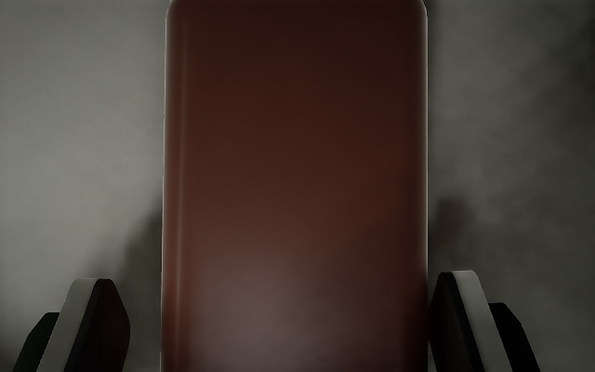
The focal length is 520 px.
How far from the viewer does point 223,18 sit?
102 millimetres

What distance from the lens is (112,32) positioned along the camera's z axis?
139 millimetres

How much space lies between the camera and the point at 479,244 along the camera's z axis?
135 millimetres

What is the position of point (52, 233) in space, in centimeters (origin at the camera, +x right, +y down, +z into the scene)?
(-6.5, 1.3, 13.8)

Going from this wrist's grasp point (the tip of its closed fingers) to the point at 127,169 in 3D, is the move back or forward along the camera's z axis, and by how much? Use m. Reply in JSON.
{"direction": "forward", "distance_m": 0.021}

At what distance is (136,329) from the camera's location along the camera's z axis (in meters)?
0.136

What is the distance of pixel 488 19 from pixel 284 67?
67 mm

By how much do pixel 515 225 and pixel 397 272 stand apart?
0.171ft

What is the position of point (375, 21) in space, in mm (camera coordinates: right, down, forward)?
(15, -32, 101)

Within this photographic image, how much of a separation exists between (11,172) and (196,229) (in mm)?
69

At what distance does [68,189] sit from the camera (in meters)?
0.138

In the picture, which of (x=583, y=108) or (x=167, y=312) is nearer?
(x=167, y=312)

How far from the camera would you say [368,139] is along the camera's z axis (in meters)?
0.101

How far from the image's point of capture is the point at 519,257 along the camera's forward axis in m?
0.135

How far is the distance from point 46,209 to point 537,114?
0.434 ft

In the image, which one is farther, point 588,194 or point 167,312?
point 588,194

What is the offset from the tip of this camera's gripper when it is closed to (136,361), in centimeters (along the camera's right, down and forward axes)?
(-3.9, 2.7, 1.9)

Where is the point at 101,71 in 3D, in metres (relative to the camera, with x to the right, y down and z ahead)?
(-0.052, -0.031, 0.139)

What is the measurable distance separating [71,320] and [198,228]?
0.093 ft

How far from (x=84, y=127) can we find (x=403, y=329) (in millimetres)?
97

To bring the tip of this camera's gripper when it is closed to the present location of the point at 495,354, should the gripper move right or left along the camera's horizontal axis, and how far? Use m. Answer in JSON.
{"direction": "right", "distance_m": 0.038}

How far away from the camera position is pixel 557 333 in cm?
13.4

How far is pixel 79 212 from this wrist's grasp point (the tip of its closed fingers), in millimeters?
59

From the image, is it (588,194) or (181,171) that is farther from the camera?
(588,194)

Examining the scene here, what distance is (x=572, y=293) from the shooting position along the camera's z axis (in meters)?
0.134
